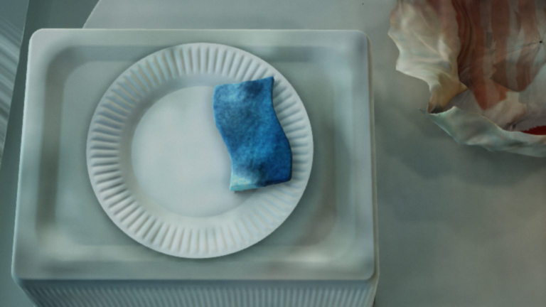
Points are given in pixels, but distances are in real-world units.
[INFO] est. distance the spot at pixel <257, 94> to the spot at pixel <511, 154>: 0.34 metres
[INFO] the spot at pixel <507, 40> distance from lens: 1.24 metres
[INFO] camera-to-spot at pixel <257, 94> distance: 1.03 metres
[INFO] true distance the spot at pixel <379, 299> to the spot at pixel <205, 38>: 0.35 metres
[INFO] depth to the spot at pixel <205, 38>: 1.07 metres
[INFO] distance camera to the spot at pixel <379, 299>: 1.15 metres
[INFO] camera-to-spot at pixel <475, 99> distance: 1.21 metres
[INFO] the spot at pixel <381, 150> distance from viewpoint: 1.20 metres
